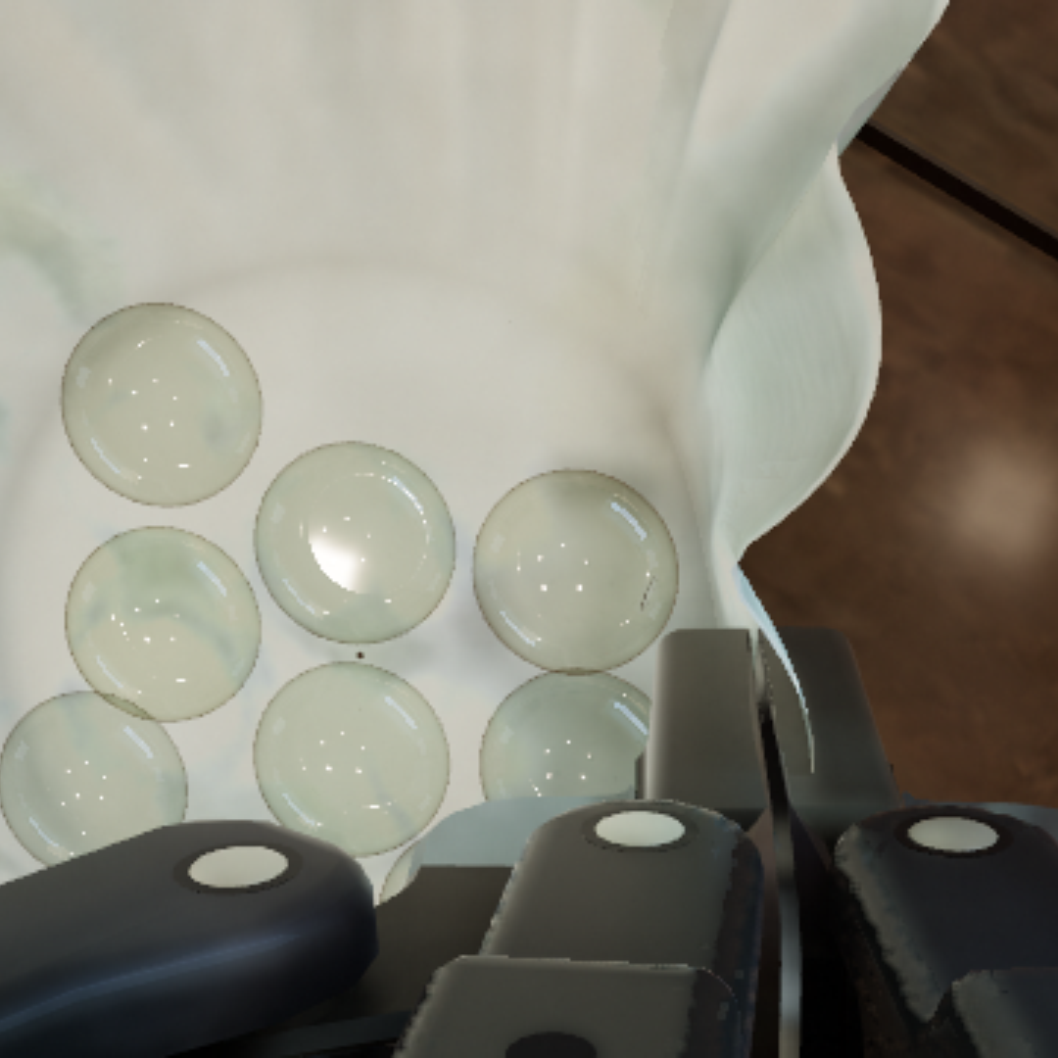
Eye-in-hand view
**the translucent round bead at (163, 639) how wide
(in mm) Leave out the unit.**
18

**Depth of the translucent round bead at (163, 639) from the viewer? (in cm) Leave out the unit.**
17.4

